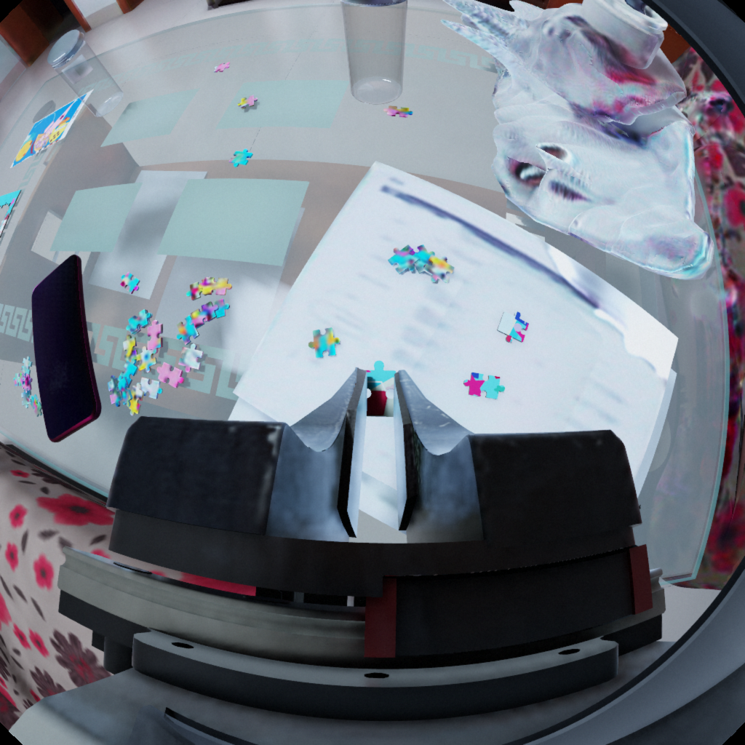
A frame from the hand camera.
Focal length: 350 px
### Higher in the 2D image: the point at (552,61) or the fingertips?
the point at (552,61)

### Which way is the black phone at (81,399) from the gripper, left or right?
left

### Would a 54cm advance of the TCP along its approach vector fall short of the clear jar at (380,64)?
nope

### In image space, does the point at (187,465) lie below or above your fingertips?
below

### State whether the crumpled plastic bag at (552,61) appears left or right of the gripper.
right

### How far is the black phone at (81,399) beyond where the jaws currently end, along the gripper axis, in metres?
0.019m

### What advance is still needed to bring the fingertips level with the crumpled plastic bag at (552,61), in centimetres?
24.3cm

